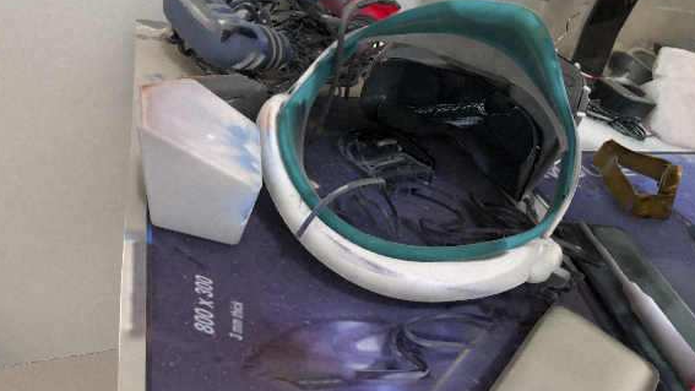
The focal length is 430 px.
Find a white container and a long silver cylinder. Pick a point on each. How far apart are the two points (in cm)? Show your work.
White container: at (220, 169), depth ≈ 24.2 cm
Long silver cylinder: at (693, 378), depth ≈ 26.0 cm
Offset across the image ≈ 30.8 cm
Depth offset = 26.0 - 24.2 = 1.8 cm
Distance = sqrt(offset across the image^2 + depth offset^2) = sqrt(30.8^2 + 1.8^2) = 30.9 cm
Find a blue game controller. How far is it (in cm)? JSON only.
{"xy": [220, 31], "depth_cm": 38.2}
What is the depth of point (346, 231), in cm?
25.8
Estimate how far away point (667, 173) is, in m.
0.412
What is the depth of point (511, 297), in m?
0.307
